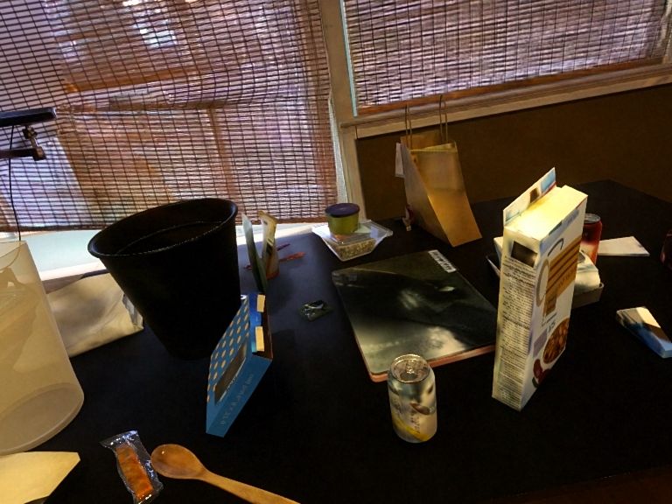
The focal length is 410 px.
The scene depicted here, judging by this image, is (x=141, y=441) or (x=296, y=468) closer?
(x=296, y=468)

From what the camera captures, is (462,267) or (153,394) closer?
(153,394)

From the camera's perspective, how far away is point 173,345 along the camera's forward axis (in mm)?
827

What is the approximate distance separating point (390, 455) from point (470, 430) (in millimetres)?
123

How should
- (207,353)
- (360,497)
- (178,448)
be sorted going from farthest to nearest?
(207,353) → (178,448) → (360,497)

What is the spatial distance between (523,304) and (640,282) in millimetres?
504

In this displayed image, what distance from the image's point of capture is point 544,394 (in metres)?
0.644

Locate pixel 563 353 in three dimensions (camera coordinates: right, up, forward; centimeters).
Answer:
(39.2, -17.5, 71.5)

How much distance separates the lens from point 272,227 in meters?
1.024

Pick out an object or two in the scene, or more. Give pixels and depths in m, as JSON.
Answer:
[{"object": "brown paper bag", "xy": [435, 149], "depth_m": 1.033}, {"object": "wooden spoon", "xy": [174, 465], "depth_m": 0.624}, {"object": "blue box", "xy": [229, 387], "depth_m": 0.644}, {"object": "snack packet", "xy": [139, 464], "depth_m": 0.613}, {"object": "black bin", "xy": [182, 294], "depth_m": 0.751}, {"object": "black laptop", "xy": [406, 301], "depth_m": 0.882}]

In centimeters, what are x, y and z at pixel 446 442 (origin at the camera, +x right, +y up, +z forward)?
(15.9, -27.3, 59.5)

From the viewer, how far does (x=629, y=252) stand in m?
0.954

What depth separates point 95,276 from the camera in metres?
1.177

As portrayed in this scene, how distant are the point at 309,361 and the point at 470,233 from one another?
594 mm

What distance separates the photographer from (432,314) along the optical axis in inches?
32.58

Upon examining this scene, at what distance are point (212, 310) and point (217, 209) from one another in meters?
0.233

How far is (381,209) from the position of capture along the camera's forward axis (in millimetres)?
2014

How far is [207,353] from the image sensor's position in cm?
84.8
